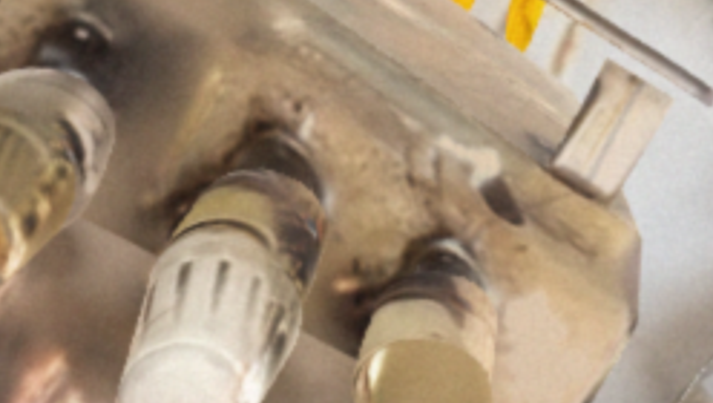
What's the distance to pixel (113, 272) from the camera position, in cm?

16.1 centimetres

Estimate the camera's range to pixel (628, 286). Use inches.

6.6 inches

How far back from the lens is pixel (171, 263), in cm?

12.9 centimetres

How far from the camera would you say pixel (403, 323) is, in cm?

14.4 centimetres

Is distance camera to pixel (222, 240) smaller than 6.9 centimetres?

no

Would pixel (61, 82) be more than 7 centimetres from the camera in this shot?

yes

